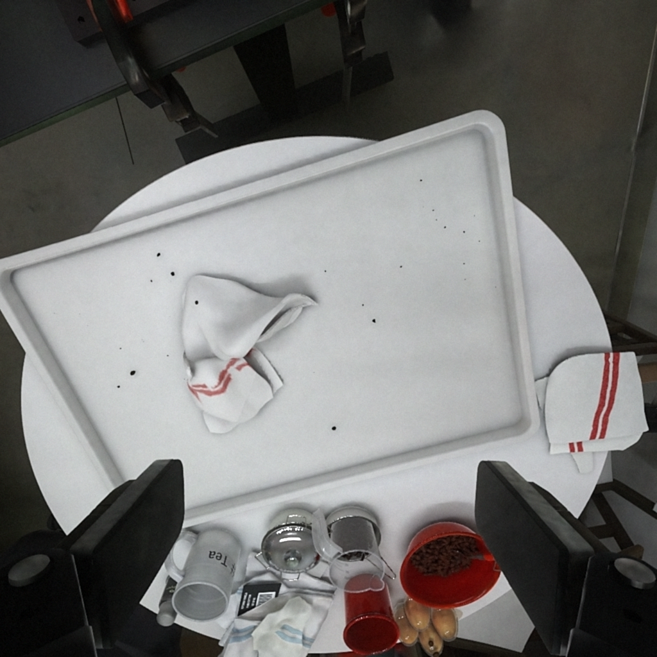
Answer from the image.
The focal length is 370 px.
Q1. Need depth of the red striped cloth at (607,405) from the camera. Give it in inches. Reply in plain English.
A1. Measured from the camera, the red striped cloth at (607,405) is 21.8 in away.

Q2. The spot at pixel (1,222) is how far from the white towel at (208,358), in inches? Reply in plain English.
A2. The direct distance between the white towel at (208,358) and the spot at pixel (1,222) works out to 44.7 in.

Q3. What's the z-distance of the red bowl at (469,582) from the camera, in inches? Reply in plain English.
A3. The camera sees the red bowl at (469,582) at a depth of 24.9 in.

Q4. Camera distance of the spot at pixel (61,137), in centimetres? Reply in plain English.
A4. The spot at pixel (61,137) is at a depth of 106.6 cm.

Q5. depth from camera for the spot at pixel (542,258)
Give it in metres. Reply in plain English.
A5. The spot at pixel (542,258) appears at a camera distance of 0.499 m.

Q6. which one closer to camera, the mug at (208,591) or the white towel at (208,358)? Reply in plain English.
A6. Of the mug at (208,591) and the white towel at (208,358), the one in front from the camera's view is the white towel.

